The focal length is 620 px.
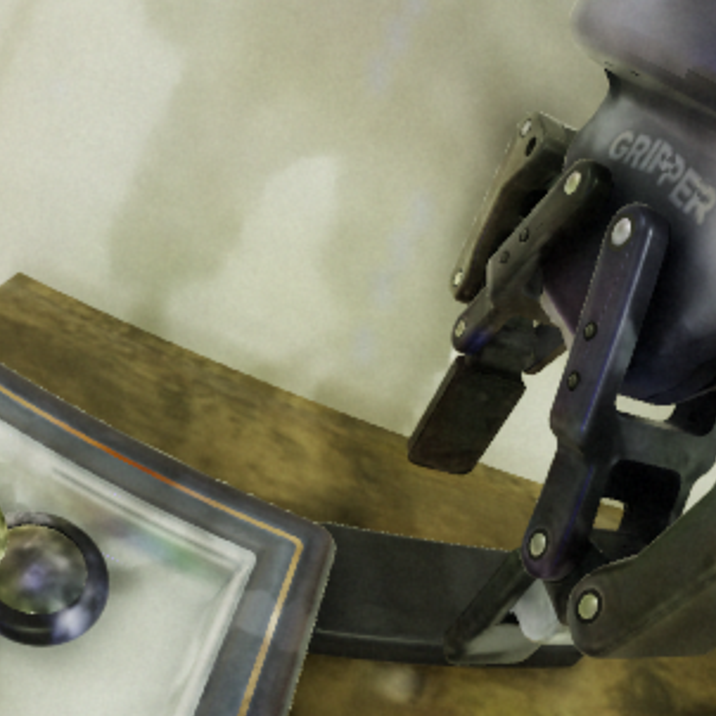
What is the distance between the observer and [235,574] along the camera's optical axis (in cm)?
14.8

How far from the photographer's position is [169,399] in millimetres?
218

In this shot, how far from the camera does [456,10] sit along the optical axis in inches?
6.72

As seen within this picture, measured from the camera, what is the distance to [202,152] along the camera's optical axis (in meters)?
0.207

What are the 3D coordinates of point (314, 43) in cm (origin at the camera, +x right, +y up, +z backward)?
(-1.6, 10.0, -18.3)

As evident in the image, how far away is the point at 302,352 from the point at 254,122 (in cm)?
8.9

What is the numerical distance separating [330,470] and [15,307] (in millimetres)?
139

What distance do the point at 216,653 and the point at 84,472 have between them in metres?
0.057

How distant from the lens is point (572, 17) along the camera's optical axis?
0.093 metres

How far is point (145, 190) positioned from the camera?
21.7 cm

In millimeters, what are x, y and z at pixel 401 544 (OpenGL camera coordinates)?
(12, -56, -182)

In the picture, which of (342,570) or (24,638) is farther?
(342,570)

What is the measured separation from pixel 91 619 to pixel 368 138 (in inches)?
6.45

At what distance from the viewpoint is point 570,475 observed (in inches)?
3.95

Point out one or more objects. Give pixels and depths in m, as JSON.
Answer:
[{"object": "dark round disc", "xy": [55, 593], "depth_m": 0.129}]

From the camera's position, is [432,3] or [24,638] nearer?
[24,638]

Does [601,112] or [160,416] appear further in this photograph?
[160,416]

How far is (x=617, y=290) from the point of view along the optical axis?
0.307 feet
